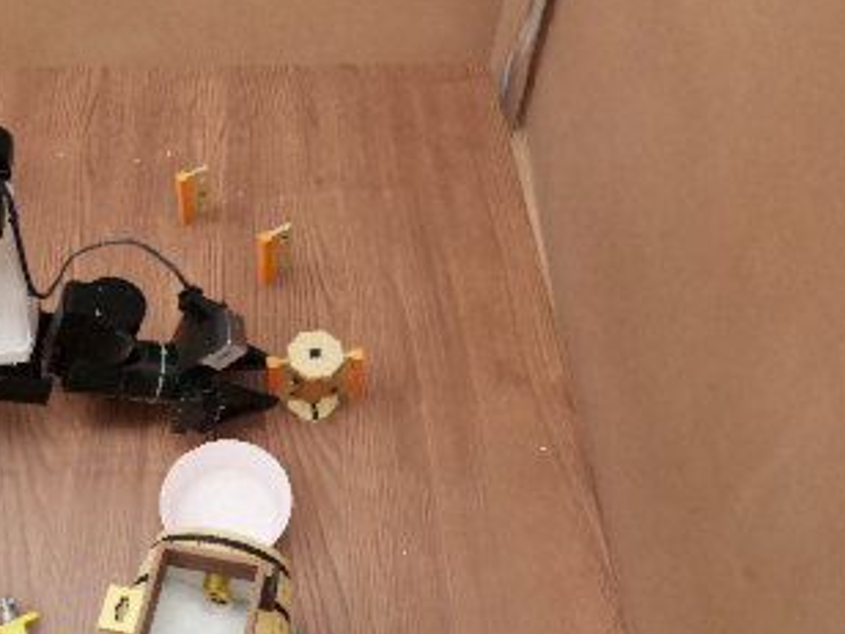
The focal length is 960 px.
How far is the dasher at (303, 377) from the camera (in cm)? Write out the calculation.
True size ≈ 9.6 cm
Edge pixels: (266, 377), (361, 377)
Apparent size = 361 - 266 = 95 px
Depth = focal length × true size / apparent size = 960 × 9.6 / 95 = 97.0 cm
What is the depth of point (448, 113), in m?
1.287
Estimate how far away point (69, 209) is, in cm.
116.2
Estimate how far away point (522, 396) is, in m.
1.010
